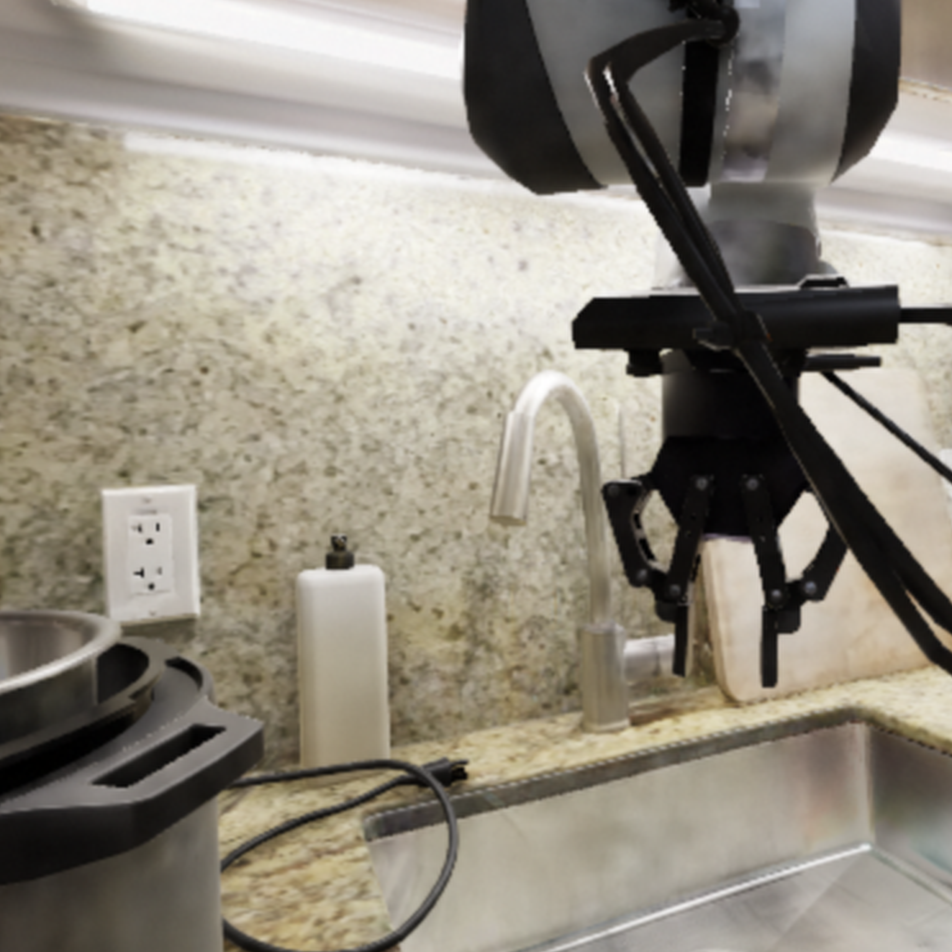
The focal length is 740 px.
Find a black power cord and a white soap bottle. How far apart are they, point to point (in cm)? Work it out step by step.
Black power cord: at (445, 773), depth ~ 61.5 cm
White soap bottle: at (345, 686), depth ~ 64.0 cm
Difference in the image plane ~ 11.2 cm
Depth difference = 64.0 - 61.5 = 2.5 cm
Distance = sqrt(difference in the image plane**2 + depth difference**2) = sqrt(11.2**2 + 2.5**2) = 11.5 cm
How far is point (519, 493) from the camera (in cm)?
57.4
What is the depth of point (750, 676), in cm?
80.3
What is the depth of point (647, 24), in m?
0.275
